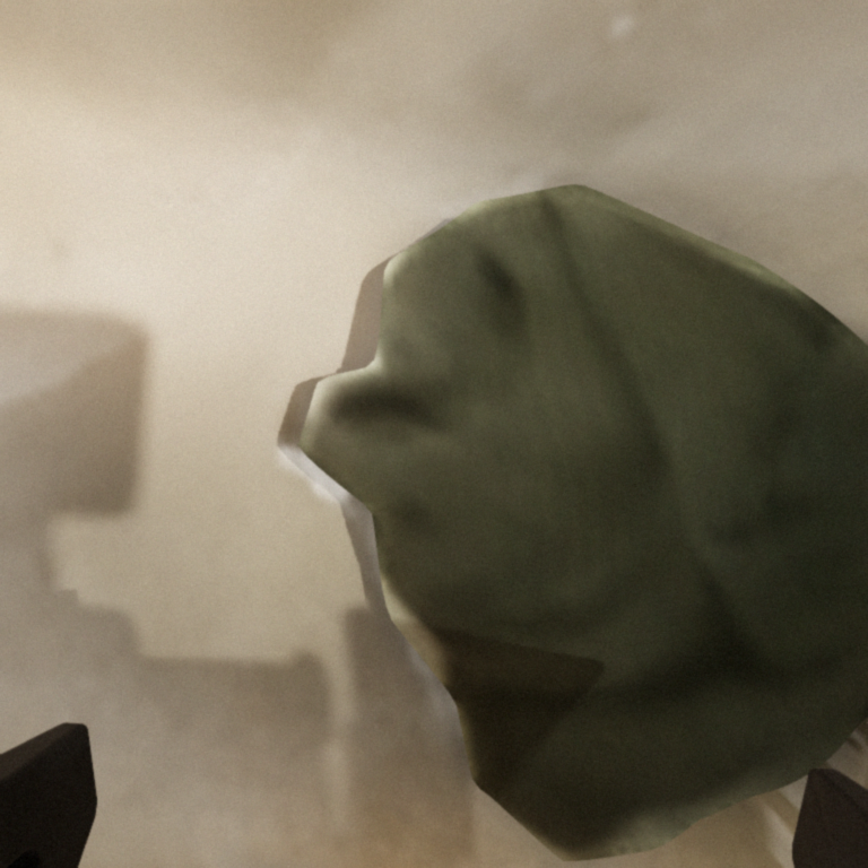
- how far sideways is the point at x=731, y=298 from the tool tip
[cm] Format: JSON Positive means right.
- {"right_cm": 5.2}
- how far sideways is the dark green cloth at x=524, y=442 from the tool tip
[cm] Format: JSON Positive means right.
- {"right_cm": 1.3}
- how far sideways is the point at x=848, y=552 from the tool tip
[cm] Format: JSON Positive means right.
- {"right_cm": 6.5}
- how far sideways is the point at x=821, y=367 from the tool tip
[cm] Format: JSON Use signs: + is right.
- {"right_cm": 6.5}
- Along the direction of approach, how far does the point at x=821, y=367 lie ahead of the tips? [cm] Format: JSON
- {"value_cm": 6.4}
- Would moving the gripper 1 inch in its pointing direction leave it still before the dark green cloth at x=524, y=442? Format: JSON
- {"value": true}
